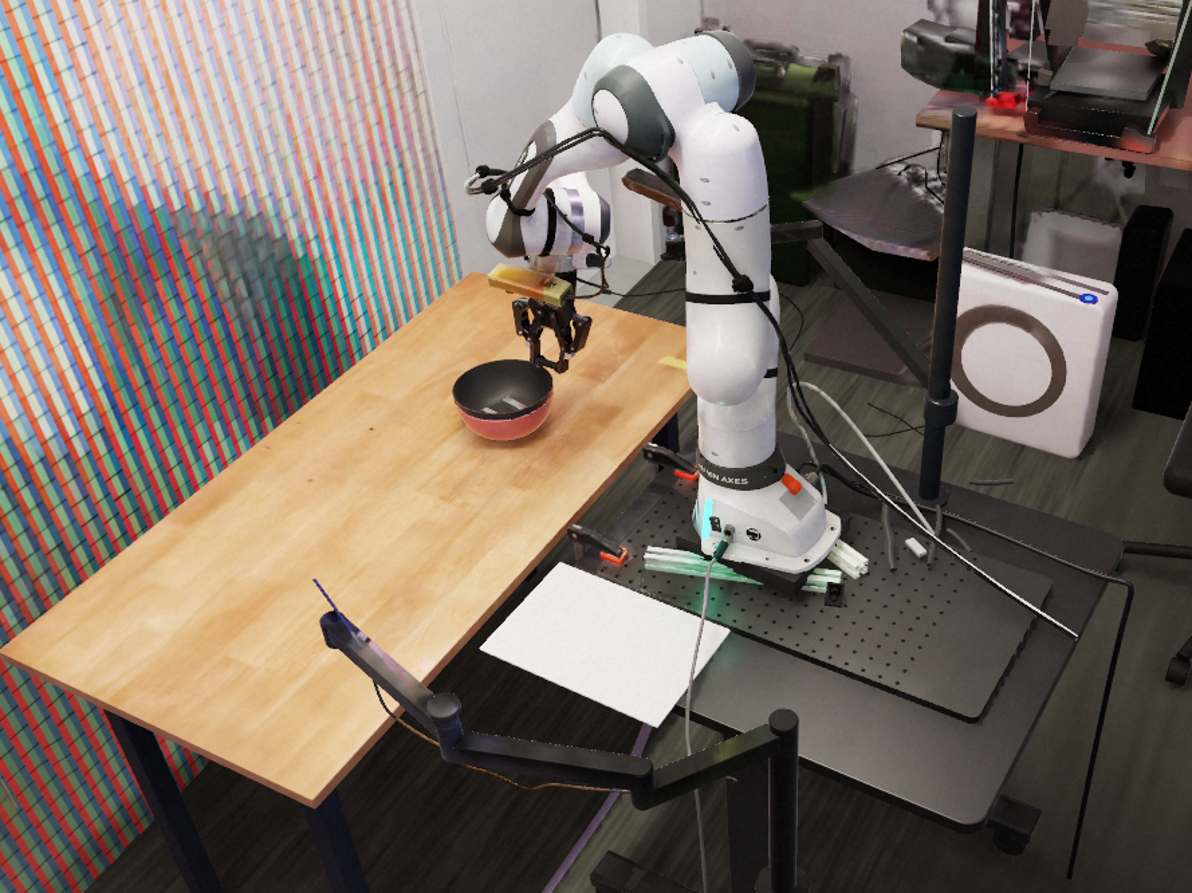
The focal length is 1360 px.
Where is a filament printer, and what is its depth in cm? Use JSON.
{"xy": [1081, 75], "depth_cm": 312.7}
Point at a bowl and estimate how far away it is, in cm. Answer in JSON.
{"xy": [534, 385], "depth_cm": 237.8}
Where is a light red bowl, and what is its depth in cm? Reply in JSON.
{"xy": [538, 419], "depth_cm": 229.0}
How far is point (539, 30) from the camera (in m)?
3.55
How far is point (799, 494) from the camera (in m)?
1.97
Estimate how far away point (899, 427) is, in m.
3.54
